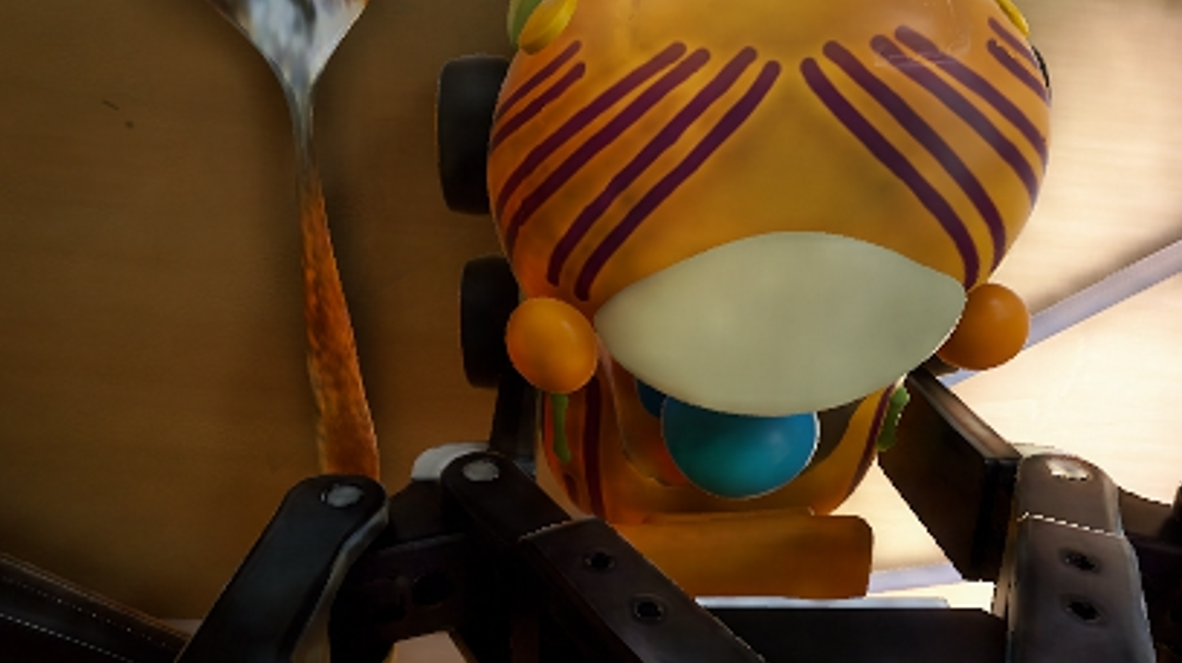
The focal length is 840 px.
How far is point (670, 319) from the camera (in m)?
0.11
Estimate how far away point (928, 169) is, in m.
0.11
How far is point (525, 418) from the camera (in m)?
0.14
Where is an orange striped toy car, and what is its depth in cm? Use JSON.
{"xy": [656, 151], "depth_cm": 11.0}
